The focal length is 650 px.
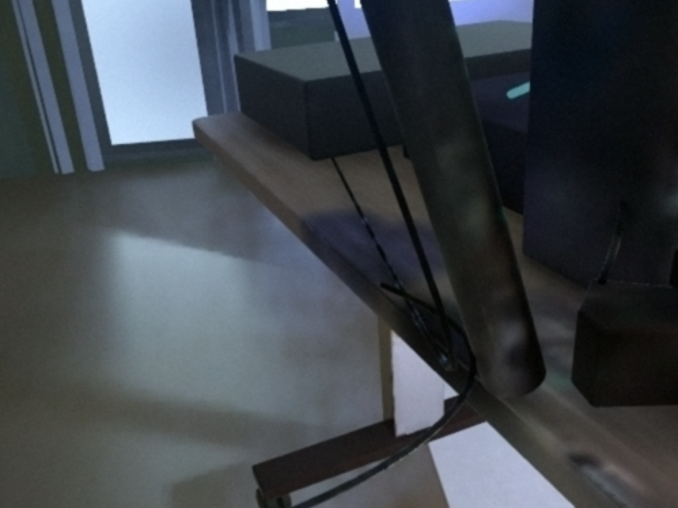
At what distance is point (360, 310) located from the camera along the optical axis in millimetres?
1861

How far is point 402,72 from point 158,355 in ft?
5.166

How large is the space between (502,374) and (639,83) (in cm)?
17.1

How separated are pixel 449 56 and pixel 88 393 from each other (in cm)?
152.7

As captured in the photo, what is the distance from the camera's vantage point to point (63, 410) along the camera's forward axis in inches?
59.58

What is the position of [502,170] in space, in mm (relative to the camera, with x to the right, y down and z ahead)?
(140, -72, 556)

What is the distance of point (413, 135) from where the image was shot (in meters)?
0.268

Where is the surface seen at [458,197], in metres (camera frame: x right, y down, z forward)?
(0.051, -0.024, 0.274)

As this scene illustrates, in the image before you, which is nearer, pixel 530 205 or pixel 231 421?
pixel 530 205

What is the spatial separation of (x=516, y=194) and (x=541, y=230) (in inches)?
4.06

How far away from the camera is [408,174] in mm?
672

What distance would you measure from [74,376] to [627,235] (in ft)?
5.082

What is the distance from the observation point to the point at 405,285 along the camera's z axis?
44.8 centimetres

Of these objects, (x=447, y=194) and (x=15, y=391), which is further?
(x=15, y=391)

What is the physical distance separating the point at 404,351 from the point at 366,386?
413 mm

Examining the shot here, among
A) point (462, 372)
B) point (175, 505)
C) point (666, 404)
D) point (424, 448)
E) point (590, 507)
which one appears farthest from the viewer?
point (424, 448)

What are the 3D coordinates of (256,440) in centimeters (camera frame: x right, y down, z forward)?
(-17.6, 39.7, 137.8)

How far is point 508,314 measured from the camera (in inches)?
11.82

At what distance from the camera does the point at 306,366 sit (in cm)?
162.1

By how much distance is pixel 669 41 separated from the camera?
1.052 ft

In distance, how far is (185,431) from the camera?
142.0 centimetres

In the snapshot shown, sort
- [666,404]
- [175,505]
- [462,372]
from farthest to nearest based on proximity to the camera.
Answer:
[175,505]
[462,372]
[666,404]

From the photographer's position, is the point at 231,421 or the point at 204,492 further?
the point at 231,421
